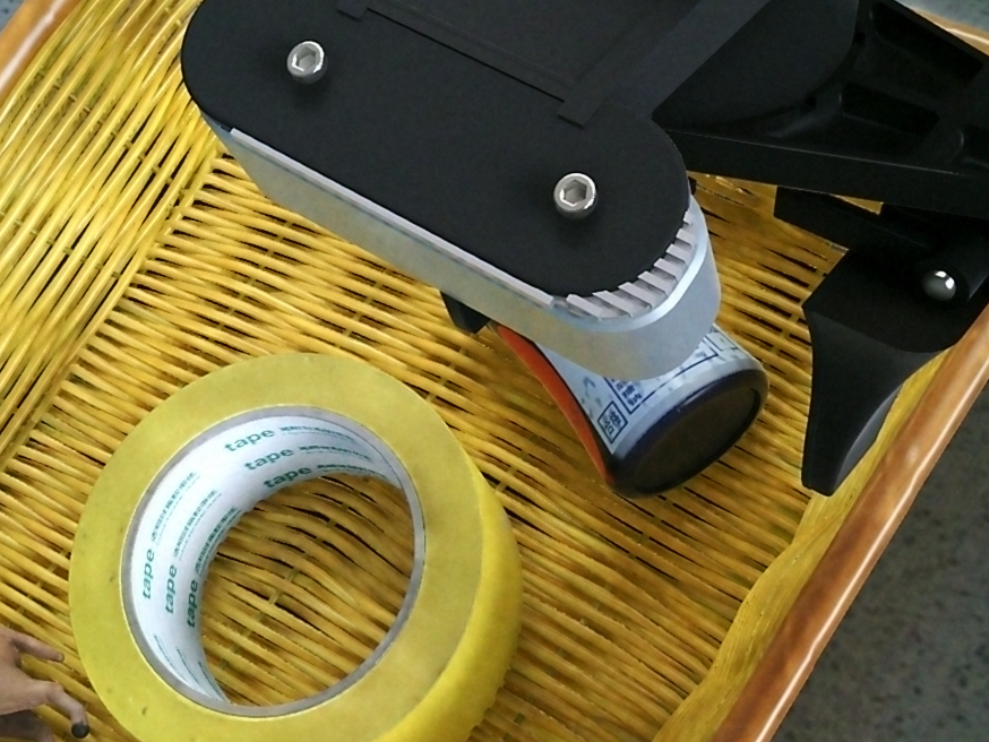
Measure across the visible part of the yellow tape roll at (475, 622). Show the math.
Physical size ≈ 11.6 cm
Edge pixels: (98, 477), (503, 679)
Apparent size = sqrt((503 - 98)^2 + (679 - 477)^2) = 453 px
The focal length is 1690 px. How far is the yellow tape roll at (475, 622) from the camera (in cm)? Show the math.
Depth = focal length * physical size / apparent size = 1690 * 11.6 / 453 = 43.3 cm
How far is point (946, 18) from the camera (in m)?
0.477
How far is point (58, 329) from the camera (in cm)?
50.3
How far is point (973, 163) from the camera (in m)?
0.263
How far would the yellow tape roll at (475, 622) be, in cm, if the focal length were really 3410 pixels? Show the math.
Depth = focal length * physical size / apparent size = 3410 * 11.6 / 453 = 87.3 cm
